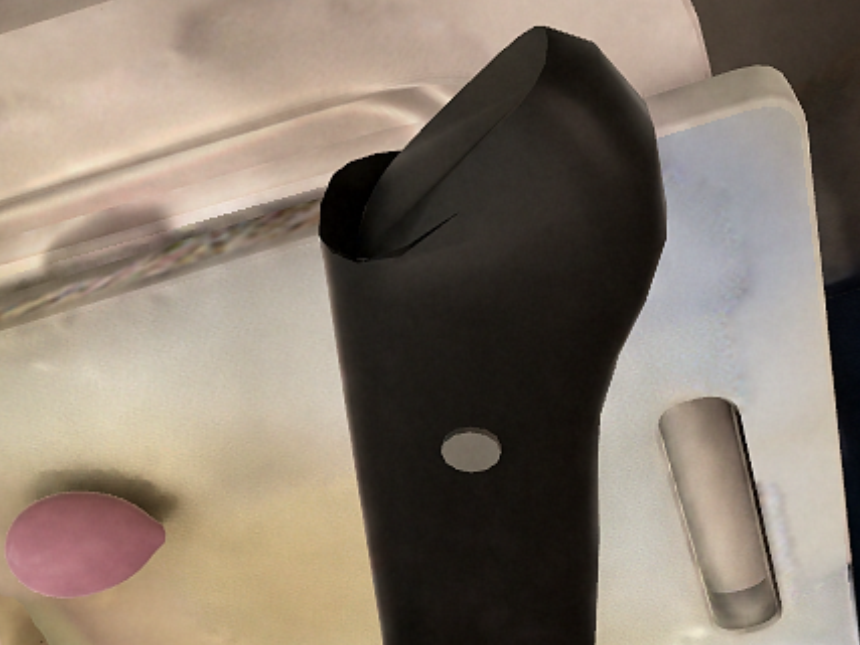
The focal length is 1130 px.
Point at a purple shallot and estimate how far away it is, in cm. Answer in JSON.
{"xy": [115, 547], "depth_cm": 22.8}
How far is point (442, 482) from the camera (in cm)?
9.4
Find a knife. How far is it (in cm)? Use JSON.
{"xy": [540, 150], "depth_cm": 7.4}
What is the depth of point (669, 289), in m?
0.216
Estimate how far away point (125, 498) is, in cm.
24.2
